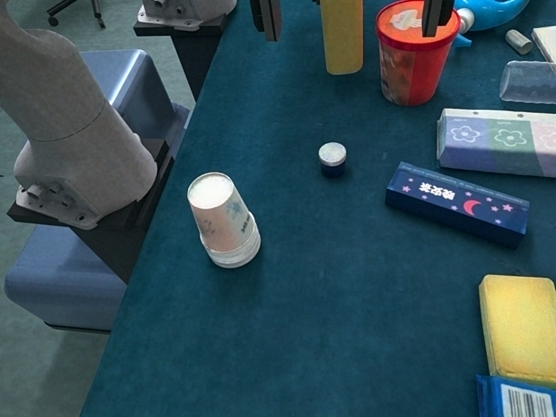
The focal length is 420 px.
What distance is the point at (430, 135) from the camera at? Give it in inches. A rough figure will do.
25 in from the camera.
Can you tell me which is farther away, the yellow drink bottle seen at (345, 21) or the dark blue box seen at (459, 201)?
I'd go with the yellow drink bottle.
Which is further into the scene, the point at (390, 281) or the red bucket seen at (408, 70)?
The red bucket seen at (408, 70), by depth.
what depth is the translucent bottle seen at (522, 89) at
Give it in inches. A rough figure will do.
It's 24 in away.
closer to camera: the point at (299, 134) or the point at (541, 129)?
the point at (541, 129)
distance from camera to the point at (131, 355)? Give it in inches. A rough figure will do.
Its depth is about 20 in.
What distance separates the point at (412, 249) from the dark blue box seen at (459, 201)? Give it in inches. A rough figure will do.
Somewhere around 3 in.
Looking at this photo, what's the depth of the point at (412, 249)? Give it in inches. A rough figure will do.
About 21 in.
